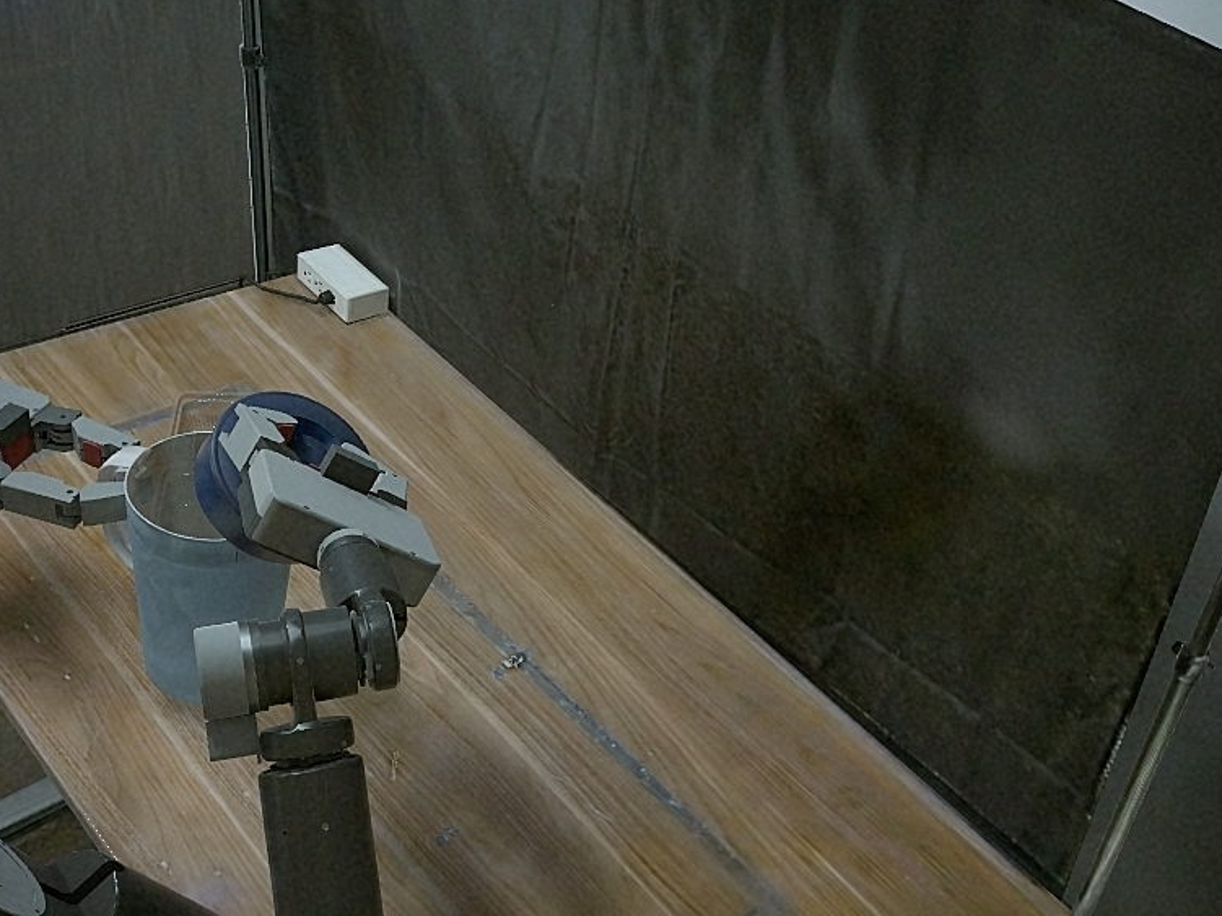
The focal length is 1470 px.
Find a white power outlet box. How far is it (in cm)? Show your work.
Location: (322, 264)
Endpoints: (307, 251), (377, 315)
Size in pixels = √((377 − 307)² + (315 − 251)²) = 95 px
True size ≈ 14.7 cm
Distance = focal length × true size / size in pixels = 1470 × 14.7 / 95 = 227.5 cm
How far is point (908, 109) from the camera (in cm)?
141.7
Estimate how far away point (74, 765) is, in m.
1.492
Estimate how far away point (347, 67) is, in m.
2.035
